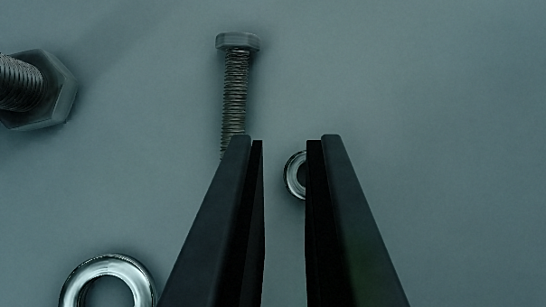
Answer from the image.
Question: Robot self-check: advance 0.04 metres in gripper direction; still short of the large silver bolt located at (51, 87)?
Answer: yes

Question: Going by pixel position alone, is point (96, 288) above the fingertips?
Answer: no

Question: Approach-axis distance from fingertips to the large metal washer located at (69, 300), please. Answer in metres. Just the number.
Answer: 0.045

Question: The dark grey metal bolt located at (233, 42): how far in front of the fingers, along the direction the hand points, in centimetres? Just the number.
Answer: 8.2

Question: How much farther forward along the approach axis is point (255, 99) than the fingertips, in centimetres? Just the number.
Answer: 8.7

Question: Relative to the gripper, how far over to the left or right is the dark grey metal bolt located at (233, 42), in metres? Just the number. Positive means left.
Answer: +0.021

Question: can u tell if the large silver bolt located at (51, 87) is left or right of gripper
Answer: left

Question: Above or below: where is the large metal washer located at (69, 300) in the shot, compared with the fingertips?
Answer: below

